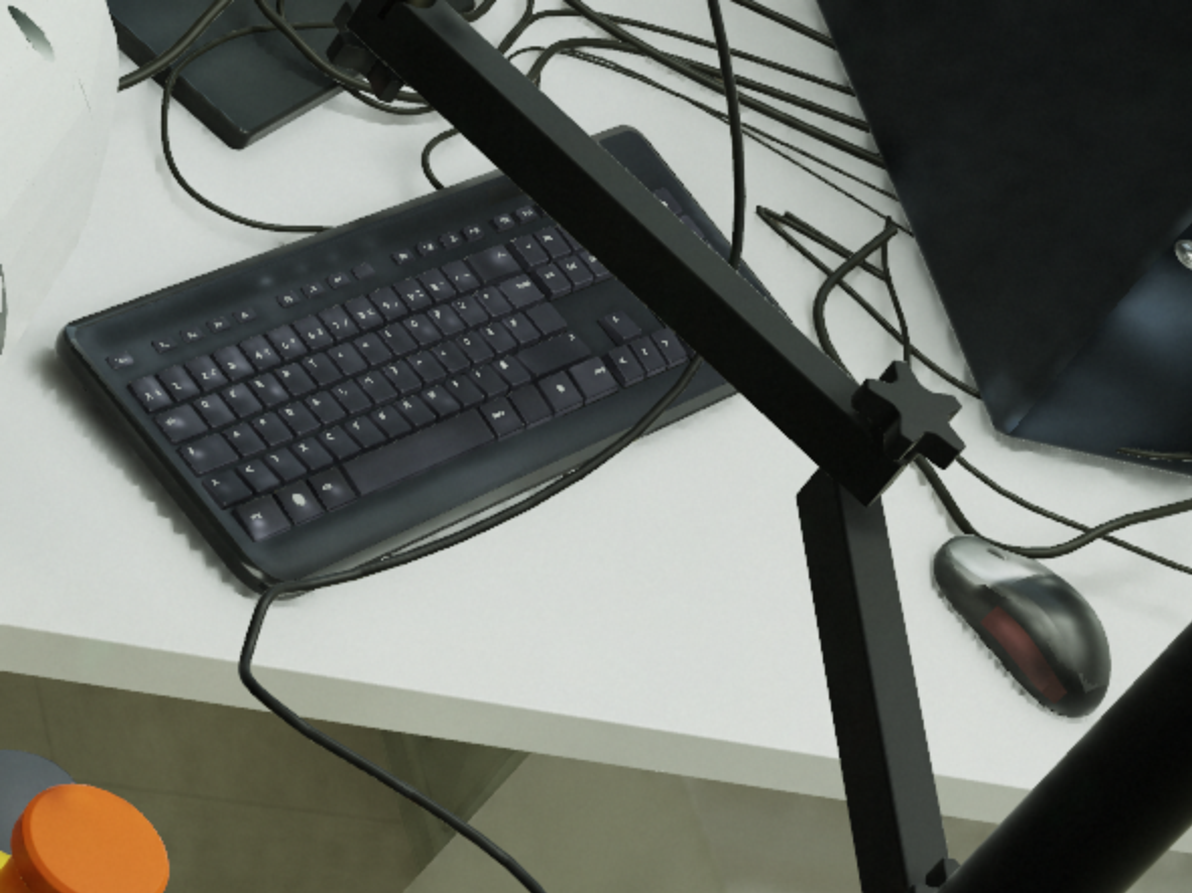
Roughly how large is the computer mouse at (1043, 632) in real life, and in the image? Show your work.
True span ≈ 11.6 cm
Opposite edges: (960, 534), (1102, 701)
Span in pixels = sqrt((1102 - 960)^2 + (701 - 534)^2) = 219 px
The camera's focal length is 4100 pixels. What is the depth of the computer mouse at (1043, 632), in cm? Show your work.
Distance from the camera = focal length * true span / span in pixels = 4100 * 11.6 / 219 = 217.2 cm
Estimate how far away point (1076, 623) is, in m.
2.079
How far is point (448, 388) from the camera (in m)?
1.954
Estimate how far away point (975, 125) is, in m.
2.277
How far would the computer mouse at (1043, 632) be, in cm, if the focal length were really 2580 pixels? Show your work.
Distance from the camera = focal length * true span / span in pixels = 2580 * 11.6 / 219 = 136.7 cm
